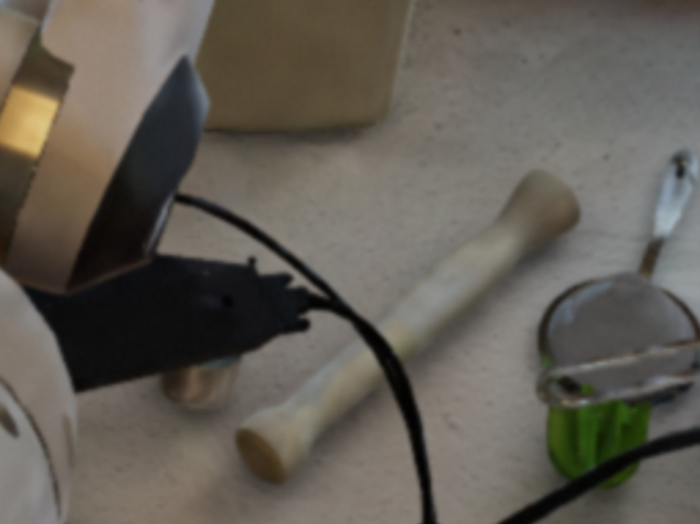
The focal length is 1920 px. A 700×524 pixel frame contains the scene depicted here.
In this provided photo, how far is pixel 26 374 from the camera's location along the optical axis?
485 mm

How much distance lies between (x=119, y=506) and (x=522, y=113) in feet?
1.352

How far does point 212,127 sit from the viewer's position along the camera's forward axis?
1.314m

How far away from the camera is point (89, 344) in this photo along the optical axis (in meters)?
0.802

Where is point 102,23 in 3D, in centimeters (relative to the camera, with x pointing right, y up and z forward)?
(-9.1, 8.8, 70.2)

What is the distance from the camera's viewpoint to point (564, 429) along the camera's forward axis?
1099mm

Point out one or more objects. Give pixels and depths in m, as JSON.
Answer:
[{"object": "conical kitchen utensil", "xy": [621, 308], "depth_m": 1.130}, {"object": "wooden pounder", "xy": [525, 220], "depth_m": 1.210}]

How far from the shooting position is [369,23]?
48.48 inches

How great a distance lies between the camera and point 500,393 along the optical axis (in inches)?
45.83

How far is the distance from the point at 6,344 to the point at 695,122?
0.902 meters

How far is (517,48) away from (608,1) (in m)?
0.083

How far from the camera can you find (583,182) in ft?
4.209

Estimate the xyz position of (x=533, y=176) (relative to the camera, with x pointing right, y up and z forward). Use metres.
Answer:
(0.115, 0.054, 1.227)

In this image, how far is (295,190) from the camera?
1280 mm
